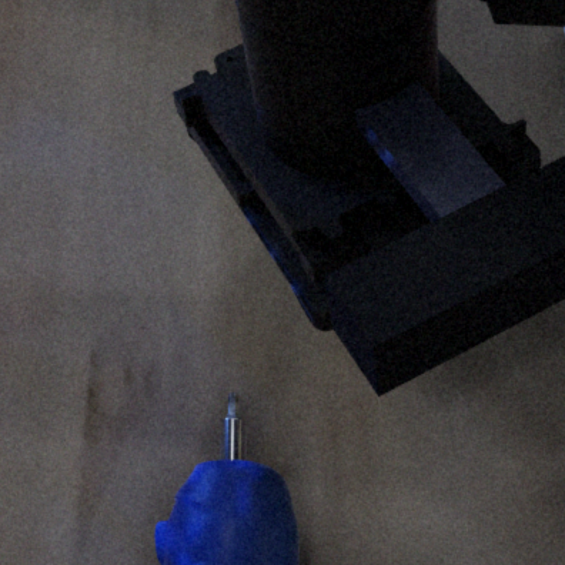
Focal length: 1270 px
(1) Tell me the distance from the viewpoint to point <6, 63>. Give it in centimetres.
Solution: ~55.6 centimeters.
(2) Tell me the distance from the viewpoint to point <39, 341>. Give it in centimetres.
Solution: ~50.2 centimeters.
(3) Tell me the distance from the viewpoint to point <336, 257>. Give it in centimetres.
Solution: ~37.5 centimeters.
(4) Tell me the distance from the viewpoint to point <518, 211>. Give it in centimetres.
Solution: ~32.9 centimeters.
(5) Tell me the distance from the viewpoint to point <525, 102>. Give it in centimetres.
Solution: ~54.2 centimeters.
(6) Tell me the distance from the viewpoint to point <405, 102>. Give it in centimetres.
Solution: ~35.6 centimeters.
(7) How much distance separates the camera from point <93, 190>, in centimetres?
Solution: ~52.9 centimeters.
